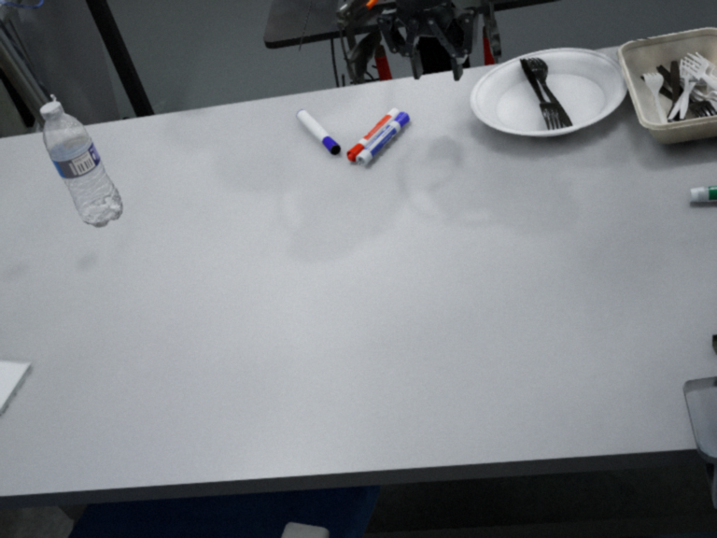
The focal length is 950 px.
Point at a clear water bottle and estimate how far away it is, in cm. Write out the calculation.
Pixel: (70, 145)
Edge pixels: (56, 118), (109, 222)
Apparent size = √((109 − 56)² + (222 − 118)²) = 117 px
Actual size ≈ 17.3 cm
Depth = focal length × actual size / apparent size = 950 × 17.3 / 117 = 140.5 cm
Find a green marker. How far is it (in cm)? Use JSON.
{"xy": [709, 191], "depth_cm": 116.3}
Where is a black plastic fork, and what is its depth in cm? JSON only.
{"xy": [539, 74], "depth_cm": 140.6}
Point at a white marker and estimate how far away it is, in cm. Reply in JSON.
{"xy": [316, 131], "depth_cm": 145.0}
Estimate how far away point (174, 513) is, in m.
1.359
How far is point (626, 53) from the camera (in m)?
1.385
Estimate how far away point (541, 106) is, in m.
1.350
